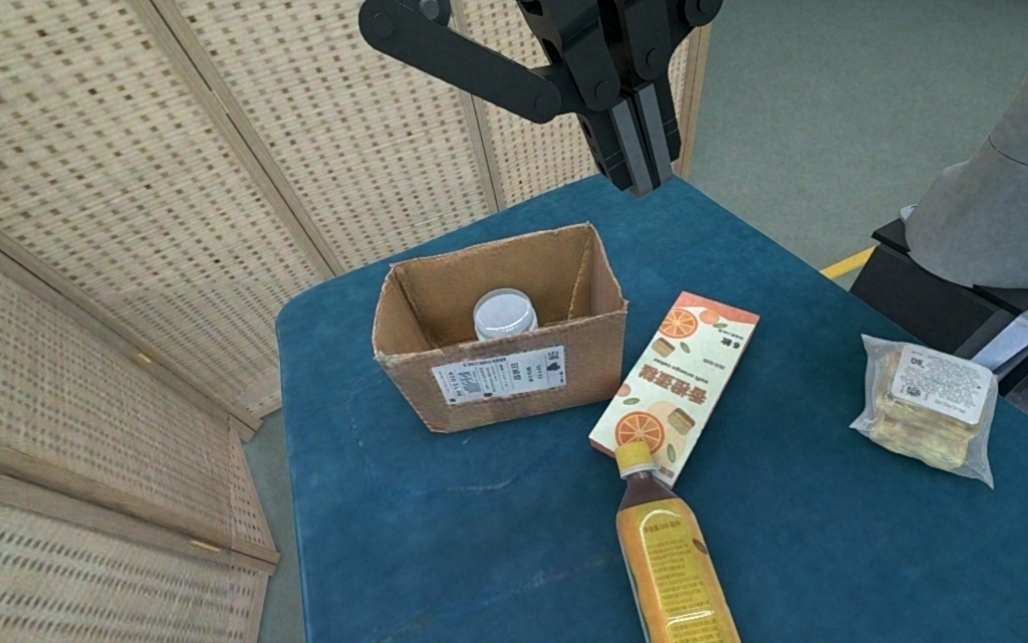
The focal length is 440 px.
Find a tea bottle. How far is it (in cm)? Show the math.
Pixel: (690, 585)
Opposite edges: (629, 576), (706, 548)
Size in pixels = sqrt((706 - 629)^2 + (576 - 548)^2) = 82 px
Real size ≈ 6.3 cm
Distance = focal length * real size / size in pixels = 440 * 6.3 / 82 = 33.8 cm
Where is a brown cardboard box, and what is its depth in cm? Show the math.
Pixel: (573, 341)
Opposite edges: (373, 357), (629, 303)
Size in pixels = sqrt((629 - 373)^2 + (357 - 303)^2) = 262 px
Real size ≈ 23.9 cm
Distance = focal length * real size / size in pixels = 440 * 23.9 / 262 = 40.1 cm
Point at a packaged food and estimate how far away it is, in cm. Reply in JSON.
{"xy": [928, 425], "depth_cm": 38.4}
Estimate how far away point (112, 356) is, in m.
1.007
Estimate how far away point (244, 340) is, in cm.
122.2
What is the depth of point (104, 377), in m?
0.937
